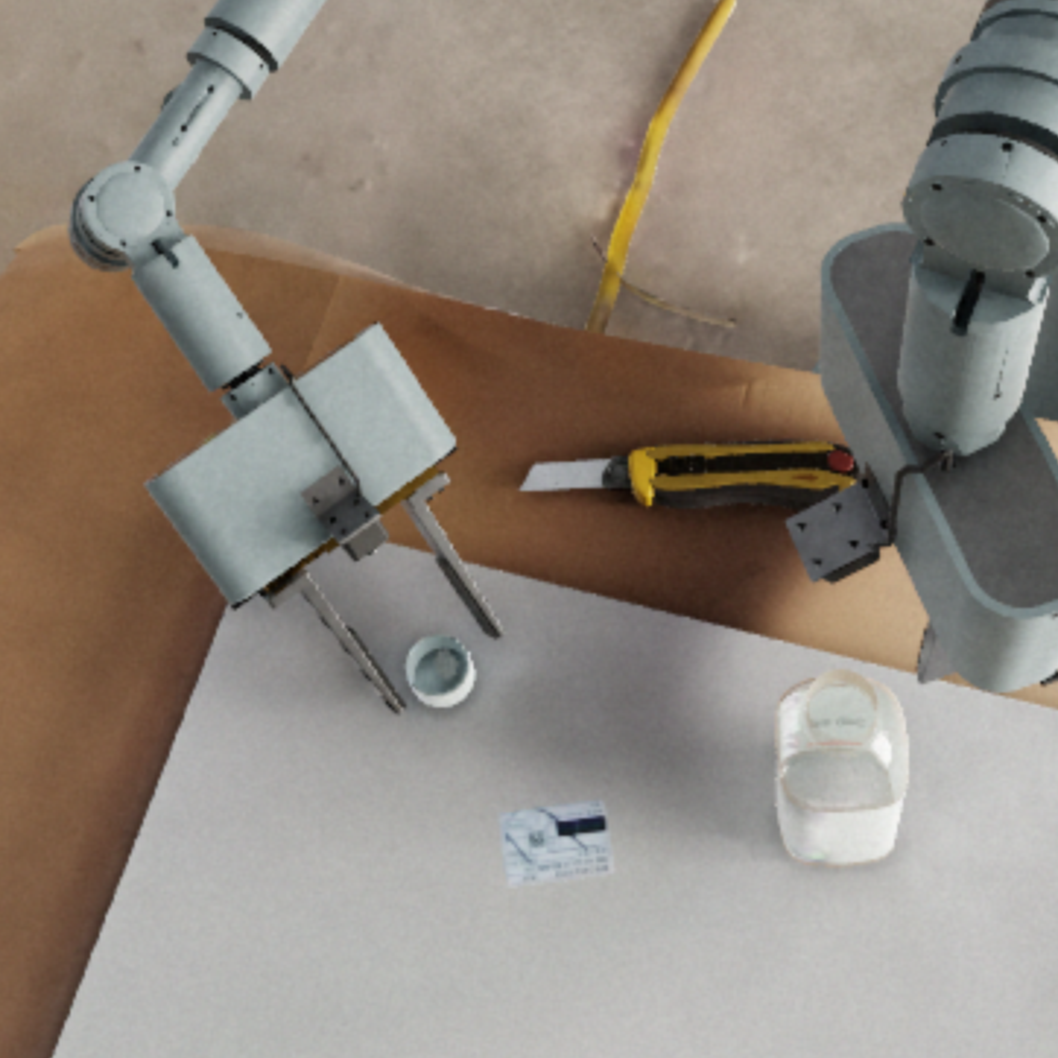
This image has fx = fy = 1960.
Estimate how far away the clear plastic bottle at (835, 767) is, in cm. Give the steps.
Physical size ≈ 6.2 cm
Endpoints: (777, 770), (908, 765)
Size in the image = √((908 - 777)² + (770 - 765)²) = 131 px
Depth = focal length · physical size / size in the image = 1960 · 6.2 / 131 = 92.8 cm
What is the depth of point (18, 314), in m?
1.431
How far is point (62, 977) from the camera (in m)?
1.102
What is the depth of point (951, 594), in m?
0.685
